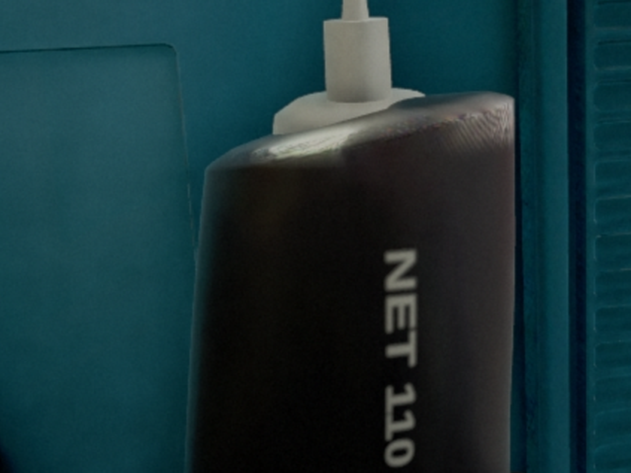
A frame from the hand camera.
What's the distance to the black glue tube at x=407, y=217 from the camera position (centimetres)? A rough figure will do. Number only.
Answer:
7
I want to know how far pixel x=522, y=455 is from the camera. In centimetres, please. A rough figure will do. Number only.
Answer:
13
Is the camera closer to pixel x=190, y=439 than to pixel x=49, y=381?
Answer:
yes
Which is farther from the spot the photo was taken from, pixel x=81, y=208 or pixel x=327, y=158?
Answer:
pixel x=81, y=208
